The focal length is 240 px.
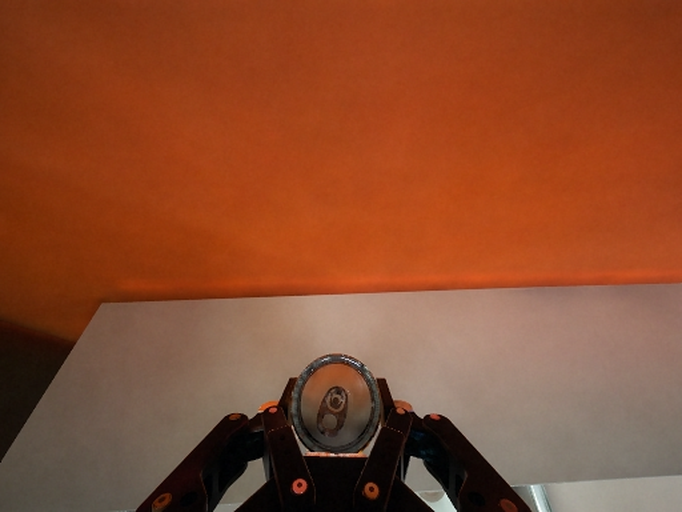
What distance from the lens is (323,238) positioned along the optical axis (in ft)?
0.73

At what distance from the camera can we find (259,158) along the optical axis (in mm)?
153

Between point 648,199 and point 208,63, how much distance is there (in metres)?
0.33

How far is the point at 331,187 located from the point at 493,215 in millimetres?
142

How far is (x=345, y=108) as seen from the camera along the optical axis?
0.427 ft

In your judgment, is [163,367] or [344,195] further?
[163,367]

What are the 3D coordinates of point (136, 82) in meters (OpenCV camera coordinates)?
(-0.100, -0.085, 0.117)

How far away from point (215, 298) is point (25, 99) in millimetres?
242

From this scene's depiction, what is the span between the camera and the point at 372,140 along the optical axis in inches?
5.74

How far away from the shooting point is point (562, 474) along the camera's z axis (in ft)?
0.69

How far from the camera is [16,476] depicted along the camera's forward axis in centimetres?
20.7

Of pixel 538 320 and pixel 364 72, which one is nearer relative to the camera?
pixel 364 72

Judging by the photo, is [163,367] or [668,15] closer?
[668,15]

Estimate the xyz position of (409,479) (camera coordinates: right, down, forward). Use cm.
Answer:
(5.9, 19.2, 20.6)

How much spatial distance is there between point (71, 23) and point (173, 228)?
13.3cm

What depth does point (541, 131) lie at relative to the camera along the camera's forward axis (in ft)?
0.47

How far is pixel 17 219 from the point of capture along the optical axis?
0.19 m
